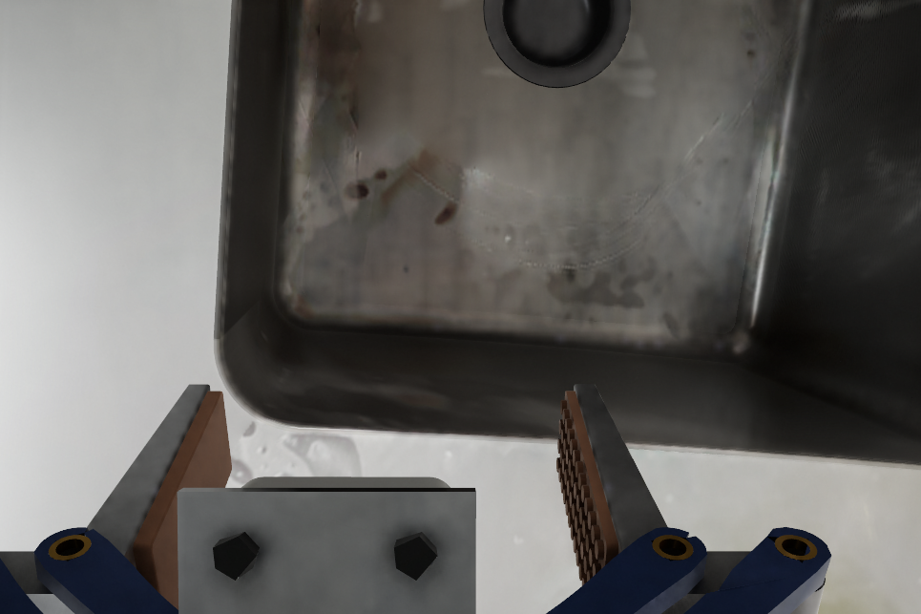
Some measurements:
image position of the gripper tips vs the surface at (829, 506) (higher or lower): higher
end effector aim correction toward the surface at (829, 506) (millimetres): 193 right; 148 down
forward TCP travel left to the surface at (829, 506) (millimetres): 169
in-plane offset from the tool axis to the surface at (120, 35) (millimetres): 113 left; 58 up
